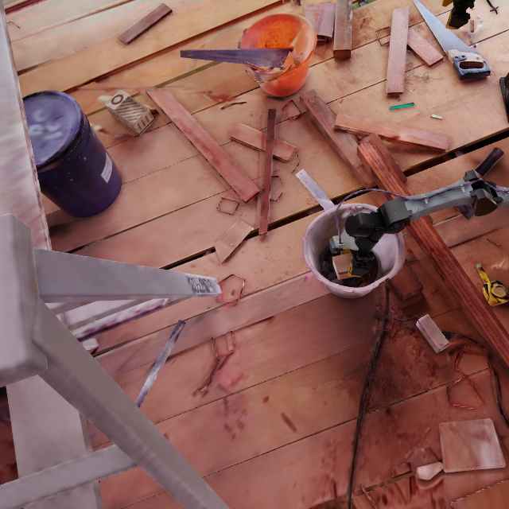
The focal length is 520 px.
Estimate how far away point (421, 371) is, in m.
1.56
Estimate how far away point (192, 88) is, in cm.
213.4
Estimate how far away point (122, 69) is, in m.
2.26
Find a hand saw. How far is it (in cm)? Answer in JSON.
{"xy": [450, 44], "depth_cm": 199.8}
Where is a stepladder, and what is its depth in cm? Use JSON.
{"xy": [88, 286], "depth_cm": 67.6}
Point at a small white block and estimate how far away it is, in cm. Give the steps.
Position in the image: (436, 337)
Endpoints: (421, 318), (443, 349)
Span in pixels = √((443 - 421)² + (349 - 318)²) = 38 px
True span ≈ 10.9 cm
Depth = focal length × true span / span in pixels = 520 × 10.9 / 38 = 149.2 cm
